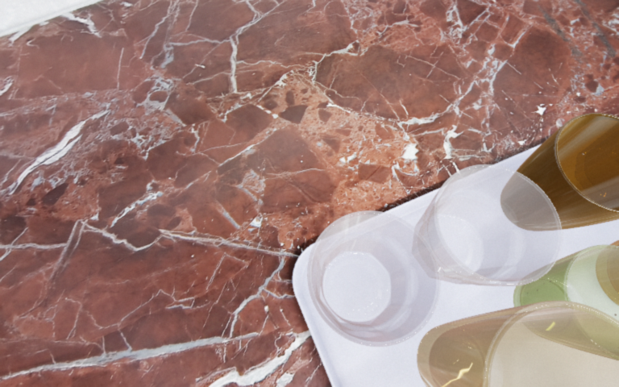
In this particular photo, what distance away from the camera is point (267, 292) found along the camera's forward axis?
295mm

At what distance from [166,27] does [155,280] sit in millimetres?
302

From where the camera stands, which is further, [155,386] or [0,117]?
[0,117]

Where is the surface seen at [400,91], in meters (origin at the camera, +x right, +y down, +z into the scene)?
(0.103, -0.114, 0.370)

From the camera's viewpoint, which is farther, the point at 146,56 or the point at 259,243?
the point at 146,56

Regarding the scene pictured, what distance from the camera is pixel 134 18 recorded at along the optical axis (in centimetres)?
40.8

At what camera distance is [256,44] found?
0.39 m

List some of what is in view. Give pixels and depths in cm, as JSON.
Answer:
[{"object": "clear glass", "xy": [379, 276], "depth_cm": 28.7}]

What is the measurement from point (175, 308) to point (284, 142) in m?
0.19

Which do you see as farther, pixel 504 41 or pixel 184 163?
pixel 504 41

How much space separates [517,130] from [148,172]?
0.39 meters

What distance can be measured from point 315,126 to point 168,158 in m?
0.16

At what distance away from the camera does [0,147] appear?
0.35m

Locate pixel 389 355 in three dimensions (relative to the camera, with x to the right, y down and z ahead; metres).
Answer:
(0.066, 0.133, 0.273)

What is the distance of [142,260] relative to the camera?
30.5cm

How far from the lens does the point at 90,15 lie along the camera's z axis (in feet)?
1.34

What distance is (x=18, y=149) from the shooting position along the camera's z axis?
34.5 centimetres

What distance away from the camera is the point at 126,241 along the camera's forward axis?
31.1 cm
